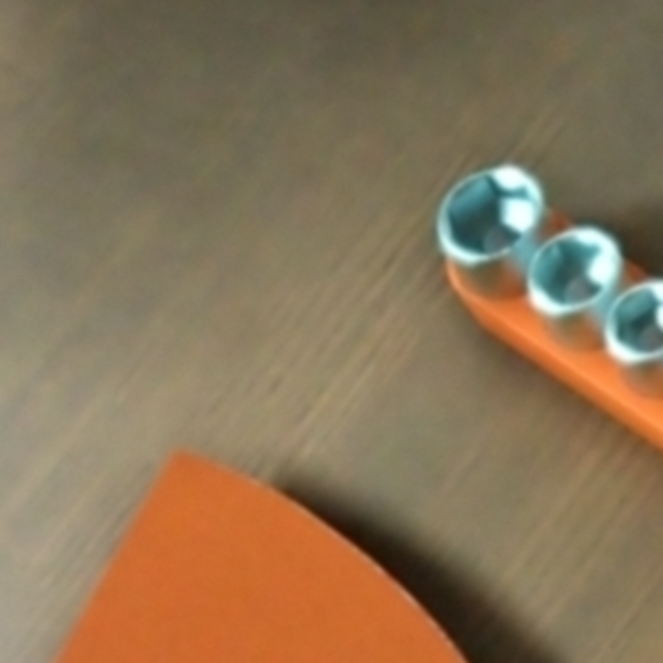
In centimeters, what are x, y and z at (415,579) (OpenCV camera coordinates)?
(1.2, 3.5, 33.1)

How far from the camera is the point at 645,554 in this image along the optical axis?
320 millimetres

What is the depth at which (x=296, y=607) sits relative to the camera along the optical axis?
1.047ft

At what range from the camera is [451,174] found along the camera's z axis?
0.36 meters

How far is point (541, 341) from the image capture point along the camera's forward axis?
0.33 meters

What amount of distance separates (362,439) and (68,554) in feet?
0.16

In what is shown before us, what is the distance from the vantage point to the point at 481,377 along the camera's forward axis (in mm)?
344

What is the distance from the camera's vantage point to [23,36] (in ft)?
1.35

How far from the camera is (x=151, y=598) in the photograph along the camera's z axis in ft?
1.08

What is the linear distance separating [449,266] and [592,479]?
39 mm

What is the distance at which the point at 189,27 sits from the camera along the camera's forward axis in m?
0.40

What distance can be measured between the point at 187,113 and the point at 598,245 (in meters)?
0.09

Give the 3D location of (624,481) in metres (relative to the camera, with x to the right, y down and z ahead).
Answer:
(0.041, 0.021, 0.327)

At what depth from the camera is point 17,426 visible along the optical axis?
37.0 centimetres

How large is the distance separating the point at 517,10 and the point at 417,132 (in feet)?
0.09

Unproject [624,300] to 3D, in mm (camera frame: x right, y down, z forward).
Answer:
(40, -4, 316)

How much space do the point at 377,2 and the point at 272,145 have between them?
0.03m
